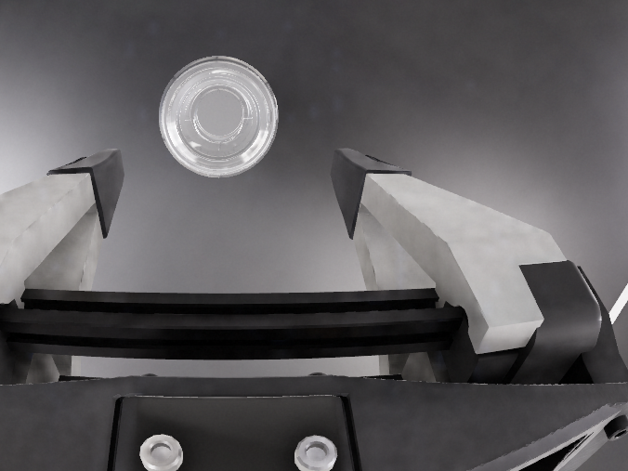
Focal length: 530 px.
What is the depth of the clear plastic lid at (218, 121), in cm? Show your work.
True size ≈ 3.8 cm
Opposite edges: (218, 67), (218, 167)
Apparent size = 167 - 67 = 100 px
Depth = focal length * true size / apparent size = 530 * 3.8 / 100 = 20.1 cm
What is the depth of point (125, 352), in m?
0.091
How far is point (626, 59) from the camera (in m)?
0.236
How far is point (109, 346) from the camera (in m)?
0.091
